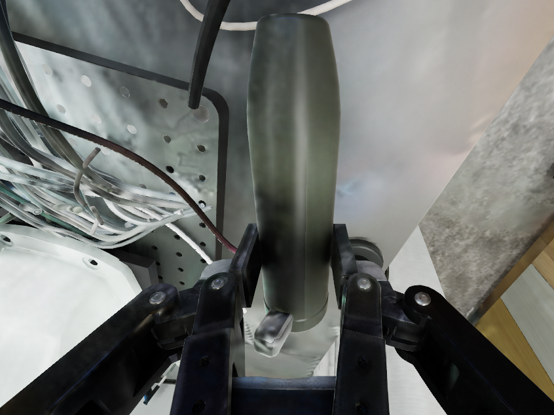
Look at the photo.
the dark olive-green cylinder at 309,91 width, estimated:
0.036 meters
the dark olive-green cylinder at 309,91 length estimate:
0.144 meters
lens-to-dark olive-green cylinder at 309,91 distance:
0.077 meters
